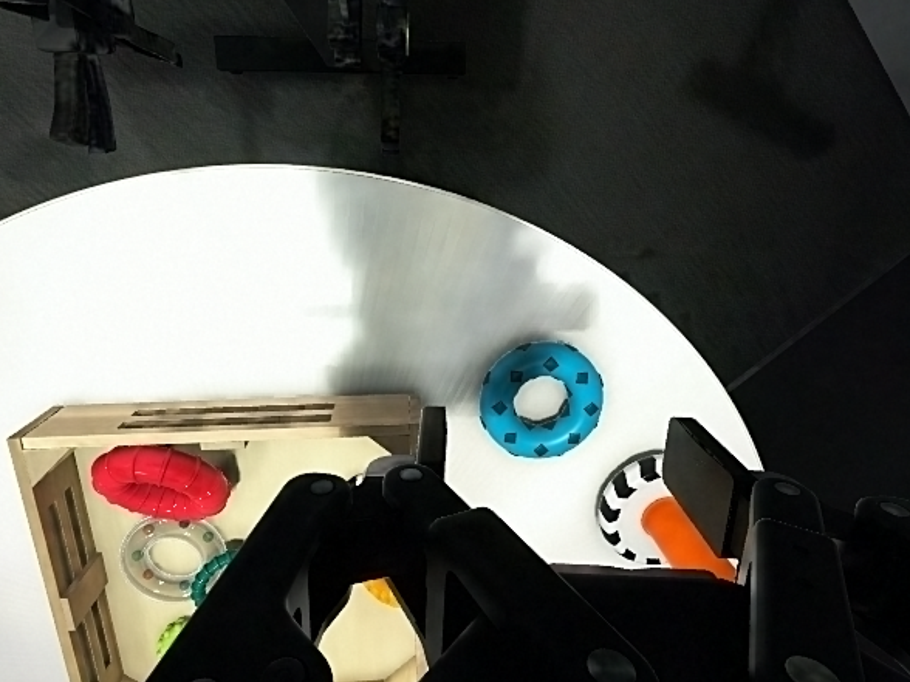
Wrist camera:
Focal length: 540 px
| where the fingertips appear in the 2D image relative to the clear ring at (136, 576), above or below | Above. |
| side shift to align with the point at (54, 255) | Left by 31 centimetres. |
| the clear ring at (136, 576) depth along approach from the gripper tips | 20 centimetres. |
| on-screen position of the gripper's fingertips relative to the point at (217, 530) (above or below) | Above. |
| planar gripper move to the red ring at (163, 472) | Left by 22 centimetres, down by 11 centimetres. |
